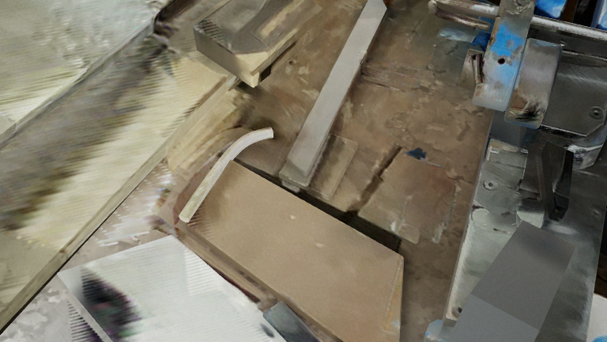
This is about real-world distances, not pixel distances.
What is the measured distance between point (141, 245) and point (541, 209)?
11.25 inches

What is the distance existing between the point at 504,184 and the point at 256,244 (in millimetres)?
184

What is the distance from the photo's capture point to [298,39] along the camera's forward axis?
65.4 cm

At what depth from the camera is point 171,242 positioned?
22.45 inches

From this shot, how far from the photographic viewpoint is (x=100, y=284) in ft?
1.805

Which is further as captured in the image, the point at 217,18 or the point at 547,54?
the point at 217,18

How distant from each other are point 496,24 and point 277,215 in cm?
20.8

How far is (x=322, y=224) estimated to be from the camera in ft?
1.872

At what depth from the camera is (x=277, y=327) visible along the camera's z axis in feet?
1.733

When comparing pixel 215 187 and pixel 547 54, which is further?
pixel 215 187

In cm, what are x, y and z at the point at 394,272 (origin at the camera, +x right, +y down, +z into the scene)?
(6.5, 7.2, 54.7)

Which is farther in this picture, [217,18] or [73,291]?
[217,18]

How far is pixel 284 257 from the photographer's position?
0.554m

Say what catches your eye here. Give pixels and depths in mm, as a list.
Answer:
- bent cream rod [205, 189]: 583 mm
- brown flat board [262, 215]: 575 mm

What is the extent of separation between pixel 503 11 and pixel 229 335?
0.291 m

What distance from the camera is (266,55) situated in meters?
0.628

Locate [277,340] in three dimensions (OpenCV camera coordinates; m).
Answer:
(-0.018, 0.116, 0.525)

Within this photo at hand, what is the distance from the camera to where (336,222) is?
0.571 metres
